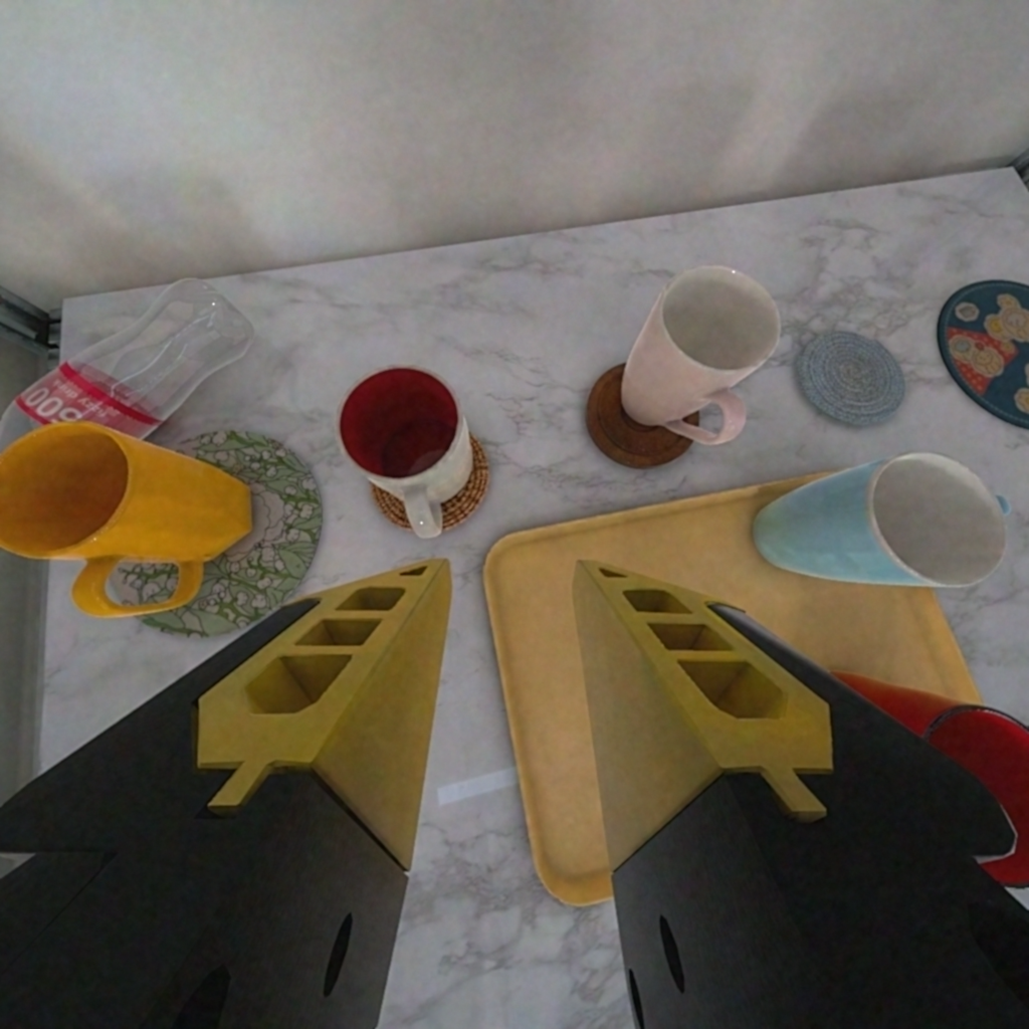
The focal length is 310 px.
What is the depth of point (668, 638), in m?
0.059
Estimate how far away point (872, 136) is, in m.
0.341
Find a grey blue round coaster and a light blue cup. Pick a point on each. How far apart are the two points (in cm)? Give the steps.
Grey blue round coaster: at (860, 396), depth: about 31.2 cm
Light blue cup: at (864, 505), depth: about 18.6 cm
Gap in the image plane: about 17.9 cm
Depth gap = 31.2 - 18.6 = 12.6 cm
Straight-line distance = sqrt(gap in the image plane^2 + depth gap^2) = sqrt(17.9^2 + 12.6^2) = 21.9 cm
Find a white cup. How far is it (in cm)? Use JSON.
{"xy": [396, 409], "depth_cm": 25.5}
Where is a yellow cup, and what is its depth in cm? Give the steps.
Location: (169, 500)
Edge pixels: (82, 611), (144, 441)
Apparent size = sqrt((144 - 82)^2 + (611 - 441)^2) = 181 px
Real size: about 10.6 cm
Distance = focal length * real size / apparent size = 310 * 10.6 / 181 = 18.2 cm
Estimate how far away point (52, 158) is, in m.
0.231
